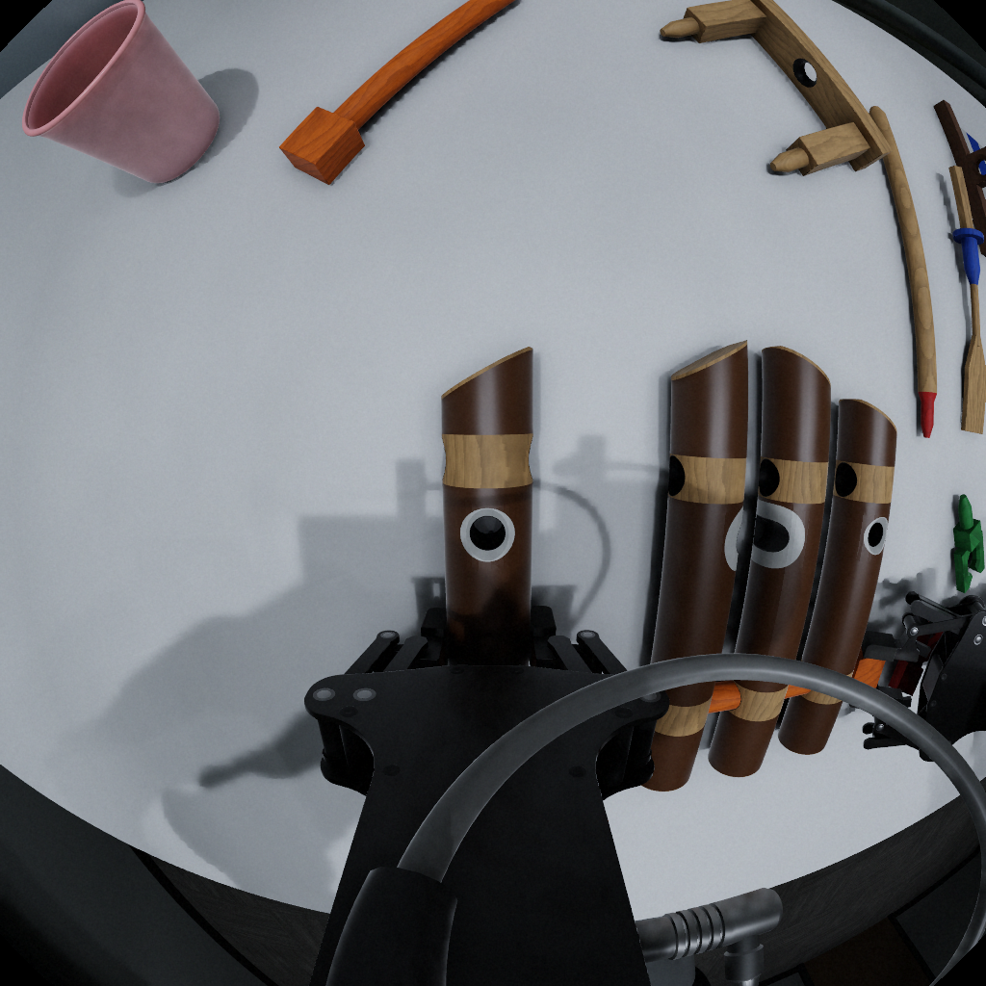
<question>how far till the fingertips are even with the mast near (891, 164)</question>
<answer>Approx. 0.5 centimeters.</answer>
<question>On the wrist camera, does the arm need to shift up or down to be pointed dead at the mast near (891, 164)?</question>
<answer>Up.</answer>
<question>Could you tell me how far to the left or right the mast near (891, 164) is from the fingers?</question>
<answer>Right by 22.3 centimeters.</answer>
